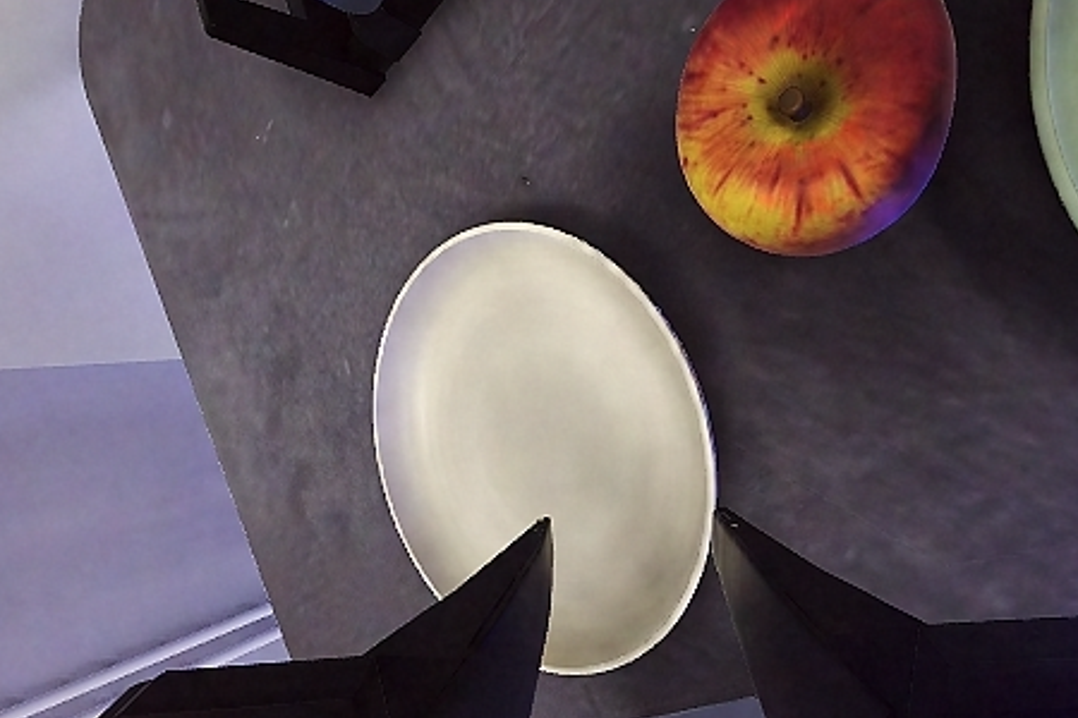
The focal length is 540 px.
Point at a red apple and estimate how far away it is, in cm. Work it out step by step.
Location: (801, 108)
Edges: (677, 95), (955, 95)
Apparent size = 955 − 677 = 278 px
True size ≈ 6.1 cm
Distance = focal length × true size / apparent size = 540 × 6.1 / 278 = 11.8 cm
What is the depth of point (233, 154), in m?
0.399
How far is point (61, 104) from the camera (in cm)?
61.2
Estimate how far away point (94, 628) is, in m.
0.852
